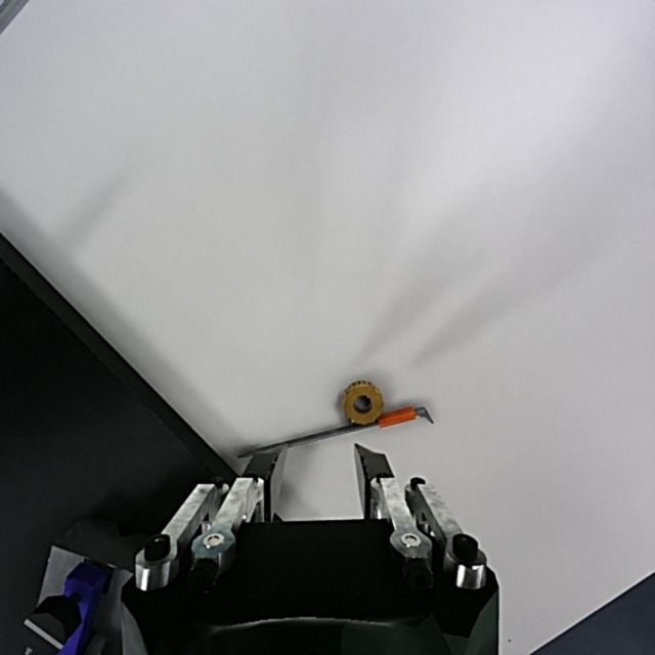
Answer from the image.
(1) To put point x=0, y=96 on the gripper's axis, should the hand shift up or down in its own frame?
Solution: up
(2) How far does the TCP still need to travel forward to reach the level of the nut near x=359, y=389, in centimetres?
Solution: 3.4 centimetres
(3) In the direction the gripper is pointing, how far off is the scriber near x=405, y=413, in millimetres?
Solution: 36 millimetres
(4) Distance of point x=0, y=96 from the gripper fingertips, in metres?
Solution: 0.319 metres
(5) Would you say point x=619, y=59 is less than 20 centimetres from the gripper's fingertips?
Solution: nope
